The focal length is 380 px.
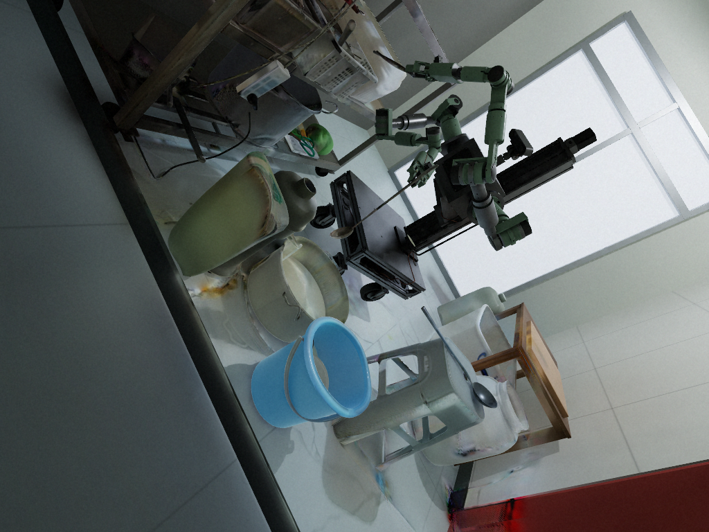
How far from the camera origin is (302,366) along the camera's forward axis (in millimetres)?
1180

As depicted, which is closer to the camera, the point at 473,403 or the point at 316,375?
the point at 316,375

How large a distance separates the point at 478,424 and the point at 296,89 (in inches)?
73.26

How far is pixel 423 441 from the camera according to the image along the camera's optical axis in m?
1.66

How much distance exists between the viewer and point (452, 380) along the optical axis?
1427 millimetres

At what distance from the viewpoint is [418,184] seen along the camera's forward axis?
151.3cm

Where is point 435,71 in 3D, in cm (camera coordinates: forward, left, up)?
(131.9, -27.9, 66.8)

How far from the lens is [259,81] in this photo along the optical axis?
4.201 ft

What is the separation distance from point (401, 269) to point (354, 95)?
862 mm

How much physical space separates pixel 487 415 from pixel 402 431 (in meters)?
0.58

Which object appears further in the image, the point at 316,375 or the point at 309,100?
the point at 309,100

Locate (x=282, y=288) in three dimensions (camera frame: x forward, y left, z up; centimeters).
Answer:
(141.0, 26.3, -8.2)

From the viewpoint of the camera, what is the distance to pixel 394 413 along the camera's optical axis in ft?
4.84

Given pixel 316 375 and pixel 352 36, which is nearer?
pixel 316 375

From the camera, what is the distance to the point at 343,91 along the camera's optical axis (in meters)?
1.55

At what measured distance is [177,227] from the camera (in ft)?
4.17

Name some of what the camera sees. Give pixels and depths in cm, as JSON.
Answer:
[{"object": "grey plastic stool", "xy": [455, 398], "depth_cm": 140.6}, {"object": "white power strip", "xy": [264, 82], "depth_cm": 129.3}, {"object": "blue plastic container", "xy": [277, 402], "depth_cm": 123.2}]

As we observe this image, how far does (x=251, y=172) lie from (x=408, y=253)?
1.22 meters
